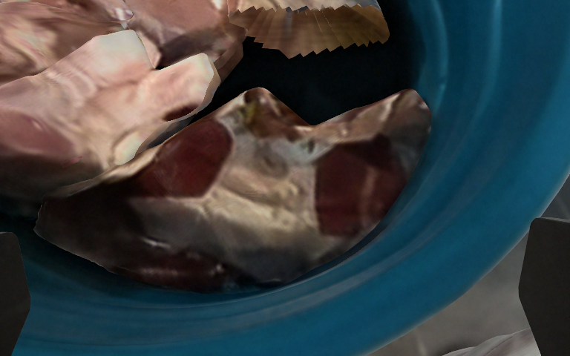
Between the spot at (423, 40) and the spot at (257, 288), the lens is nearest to the spot at (257, 288).
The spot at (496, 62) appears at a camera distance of 25.8 cm.
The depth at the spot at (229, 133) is 28.8 cm.
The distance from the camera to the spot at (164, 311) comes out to 23.1 cm.
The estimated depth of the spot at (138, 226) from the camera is 28.3 cm.
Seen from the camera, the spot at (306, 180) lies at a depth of 28.5 cm.
